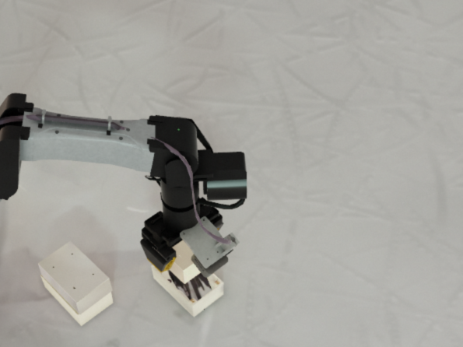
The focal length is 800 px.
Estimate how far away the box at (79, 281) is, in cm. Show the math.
Real size ≈ 11.5 cm
Edge pixels: (51, 253), (98, 300)
Size in the image = √((98 - 51)² + (300 - 253)²) = 66 px
Distance from the camera = focal length × real size / size in the image = 800 × 11.5 / 66 = 139.4 cm
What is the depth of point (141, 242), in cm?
125.8
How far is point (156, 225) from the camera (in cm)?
123.7
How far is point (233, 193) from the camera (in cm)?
116.5
